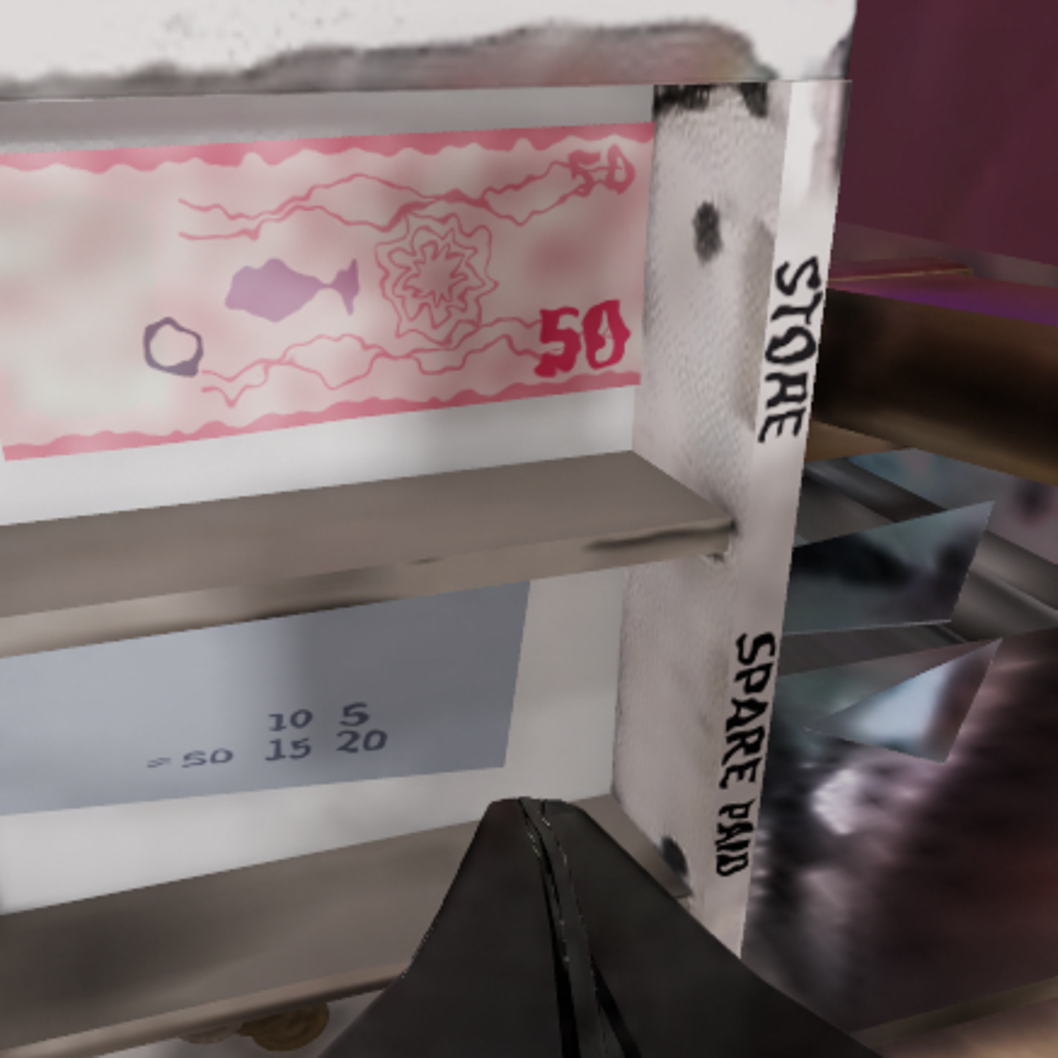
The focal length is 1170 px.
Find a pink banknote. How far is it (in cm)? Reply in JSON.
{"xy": [165, 335], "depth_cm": 26.3}
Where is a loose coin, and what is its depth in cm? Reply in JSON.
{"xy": [315, 1022], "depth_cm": 37.2}
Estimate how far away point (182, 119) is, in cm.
25.3
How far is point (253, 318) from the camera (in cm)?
26.9
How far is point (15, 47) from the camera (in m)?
0.190
